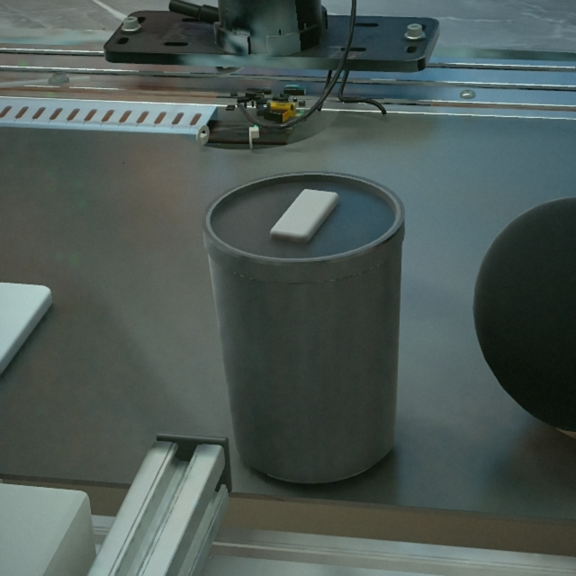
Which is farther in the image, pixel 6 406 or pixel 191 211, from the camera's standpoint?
pixel 191 211

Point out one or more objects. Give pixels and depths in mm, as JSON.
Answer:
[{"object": "dark grey container", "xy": [286, 379], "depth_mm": 734}]

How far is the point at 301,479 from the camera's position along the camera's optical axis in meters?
0.76

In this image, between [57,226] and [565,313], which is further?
[57,226]

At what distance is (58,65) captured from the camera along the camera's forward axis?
1192 mm

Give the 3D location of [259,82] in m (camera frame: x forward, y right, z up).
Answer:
(1.149, -0.018, 0.128)

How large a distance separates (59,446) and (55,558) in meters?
0.14

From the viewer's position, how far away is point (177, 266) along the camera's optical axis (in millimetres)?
941

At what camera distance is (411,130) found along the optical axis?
1.07m

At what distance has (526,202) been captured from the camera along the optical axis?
98.5 centimetres

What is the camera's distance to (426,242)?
950 millimetres

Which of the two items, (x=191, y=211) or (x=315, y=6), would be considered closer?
(x=191, y=211)

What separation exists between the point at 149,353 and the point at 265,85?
1.057 feet

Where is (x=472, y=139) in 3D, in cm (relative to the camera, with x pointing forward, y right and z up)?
(105.9, 10.6, 8.6)

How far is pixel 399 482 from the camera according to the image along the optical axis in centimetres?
76.3

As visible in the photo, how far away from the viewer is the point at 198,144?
41.73 inches

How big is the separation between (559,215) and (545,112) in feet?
1.16
